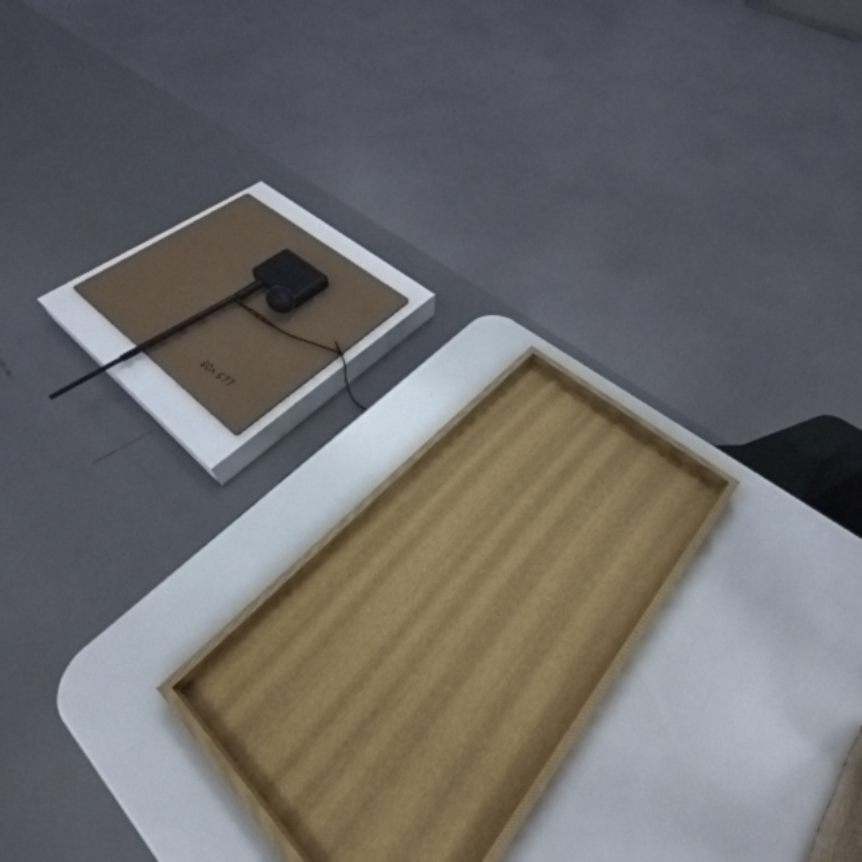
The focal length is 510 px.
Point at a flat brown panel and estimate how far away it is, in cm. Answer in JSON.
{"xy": [220, 379], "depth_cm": 142.8}
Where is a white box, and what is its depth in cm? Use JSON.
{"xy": [381, 340], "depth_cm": 156.4}
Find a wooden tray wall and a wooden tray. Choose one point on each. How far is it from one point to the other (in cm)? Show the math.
Wooden tray wall: pixel (509, 373), depth ≈ 57.8 cm
Wooden tray: pixel (407, 655), depth ≈ 43.1 cm
Offset across the image ≈ 27.5 cm
Depth offset = 57.8 - 43.1 = 14.7 cm
Total distance = √(offset across the image² + depth offset²) = √(27.5² + 14.7²) = 31.2 cm
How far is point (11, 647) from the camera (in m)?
1.15
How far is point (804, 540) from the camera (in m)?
0.51
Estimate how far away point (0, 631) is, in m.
1.16
